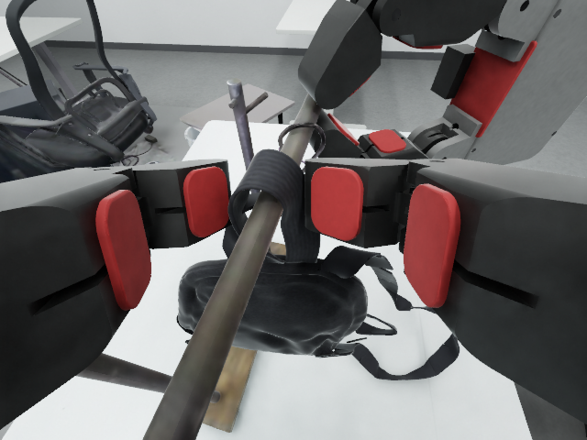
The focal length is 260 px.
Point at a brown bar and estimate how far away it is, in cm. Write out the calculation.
Position in the image: (223, 319)
Edge pixels: (201, 314), (237, 331)
Apparent size = √((237 - 201)² + (331 - 314)²) = 40 px
Actual size ≈ 1.5 cm
Distance from the camera = focal length × actual size / apparent size = 260 × 1.5 / 40 = 9.8 cm
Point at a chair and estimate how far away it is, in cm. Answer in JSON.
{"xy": [60, 63], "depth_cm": 105.9}
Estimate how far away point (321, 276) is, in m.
0.210
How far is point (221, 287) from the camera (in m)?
0.104
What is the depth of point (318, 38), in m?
0.174
